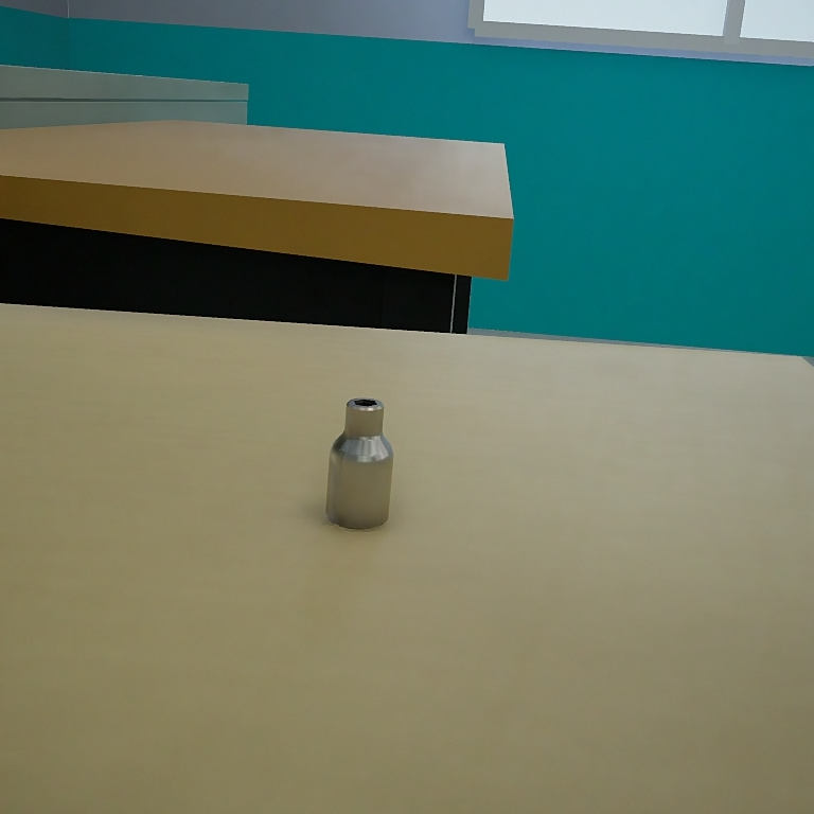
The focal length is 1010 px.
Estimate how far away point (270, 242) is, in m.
0.72
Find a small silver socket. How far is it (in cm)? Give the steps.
Location: (368, 506)
Edges: (355, 528), (366, 397)
Size in pixels = sqrt((366 - 355)**2 + (528 - 397)**2) = 131 px
Real size ~ 2.4 cm
Depth = focal length * real size / size in pixels = 1010 * 2.4 / 131 = 18.5 cm
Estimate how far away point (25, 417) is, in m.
0.24
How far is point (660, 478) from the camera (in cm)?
22.5
